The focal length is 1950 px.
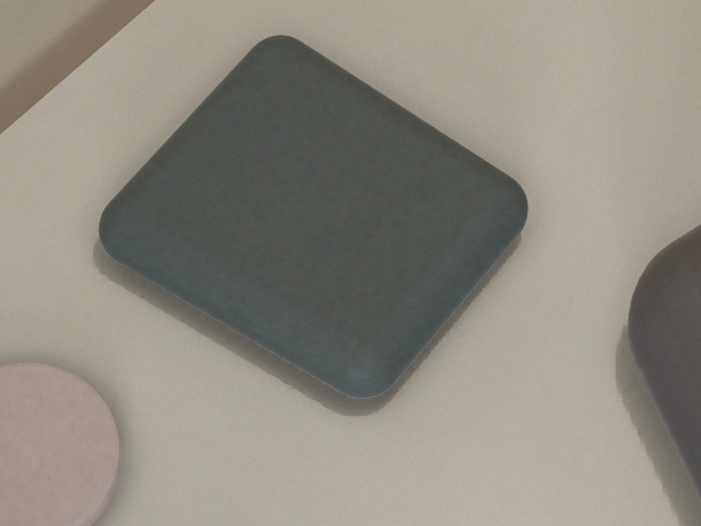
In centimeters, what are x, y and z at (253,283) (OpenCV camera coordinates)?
(-3.3, 0.7, 65.4)

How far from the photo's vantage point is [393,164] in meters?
0.68

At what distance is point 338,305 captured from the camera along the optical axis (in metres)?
0.65

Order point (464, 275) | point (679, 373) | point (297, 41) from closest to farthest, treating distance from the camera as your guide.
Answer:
1. point (679, 373)
2. point (464, 275)
3. point (297, 41)

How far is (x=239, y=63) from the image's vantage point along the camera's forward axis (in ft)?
2.30

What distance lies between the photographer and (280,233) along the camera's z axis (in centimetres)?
66.3

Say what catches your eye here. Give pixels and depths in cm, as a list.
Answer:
- flat grey-green case [315,195]: 66.9 cm

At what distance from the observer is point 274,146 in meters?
0.68

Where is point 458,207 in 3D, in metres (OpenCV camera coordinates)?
(0.037, -0.019, 0.667)

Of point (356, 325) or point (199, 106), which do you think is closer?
point (356, 325)

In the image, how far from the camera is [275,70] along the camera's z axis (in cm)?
69.3

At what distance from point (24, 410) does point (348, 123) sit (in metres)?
0.15

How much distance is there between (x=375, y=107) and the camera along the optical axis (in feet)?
2.25

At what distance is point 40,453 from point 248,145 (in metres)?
0.13

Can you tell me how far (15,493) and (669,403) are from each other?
21.5cm

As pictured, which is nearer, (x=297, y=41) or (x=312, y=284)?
(x=312, y=284)

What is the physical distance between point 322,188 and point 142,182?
2.46 inches

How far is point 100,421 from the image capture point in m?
0.65
